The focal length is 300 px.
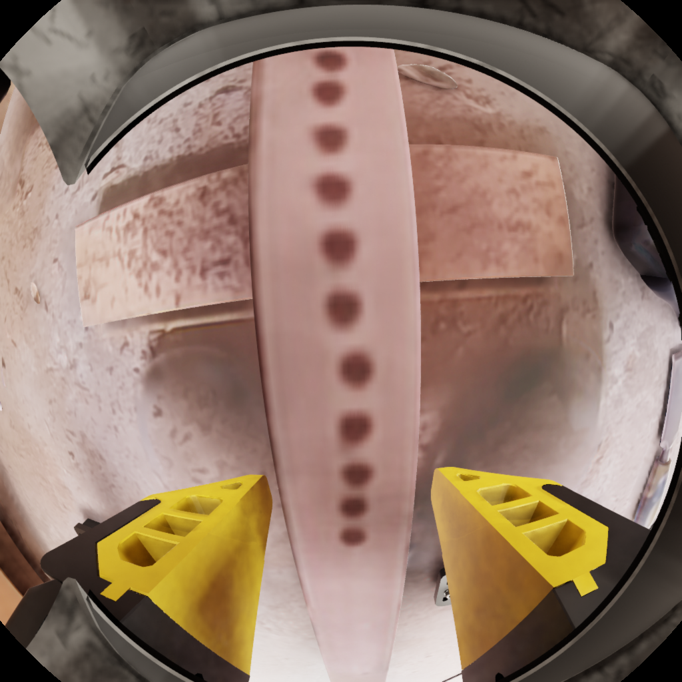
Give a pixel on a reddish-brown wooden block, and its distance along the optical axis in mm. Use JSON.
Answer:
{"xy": [144, 244], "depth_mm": 165}

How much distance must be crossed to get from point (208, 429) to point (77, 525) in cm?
30.6

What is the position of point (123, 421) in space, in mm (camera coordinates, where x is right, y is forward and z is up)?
(-202, 226, -75)

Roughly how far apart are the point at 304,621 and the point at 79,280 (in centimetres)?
45.5

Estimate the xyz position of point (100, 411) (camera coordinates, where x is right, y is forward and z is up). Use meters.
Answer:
(-0.235, 0.226, -0.069)

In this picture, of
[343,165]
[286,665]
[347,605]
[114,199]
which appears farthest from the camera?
[286,665]

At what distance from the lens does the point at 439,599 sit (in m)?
0.220

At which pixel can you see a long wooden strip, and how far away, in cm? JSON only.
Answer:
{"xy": [324, 403], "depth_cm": 5.6}

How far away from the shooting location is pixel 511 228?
152 millimetres

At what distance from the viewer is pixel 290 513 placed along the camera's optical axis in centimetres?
6.2

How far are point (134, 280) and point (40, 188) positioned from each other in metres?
0.230

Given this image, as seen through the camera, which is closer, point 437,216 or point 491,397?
point 437,216

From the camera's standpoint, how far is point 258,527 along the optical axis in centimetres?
7.5

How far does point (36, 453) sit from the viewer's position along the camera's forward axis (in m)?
0.253

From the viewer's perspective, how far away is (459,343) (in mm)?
197

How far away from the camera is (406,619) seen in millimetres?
266

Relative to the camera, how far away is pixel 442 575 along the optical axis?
0.701 ft

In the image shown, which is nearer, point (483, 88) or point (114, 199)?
point (483, 88)

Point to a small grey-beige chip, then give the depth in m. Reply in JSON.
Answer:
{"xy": [429, 76], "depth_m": 0.155}

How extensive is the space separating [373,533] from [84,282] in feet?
0.817
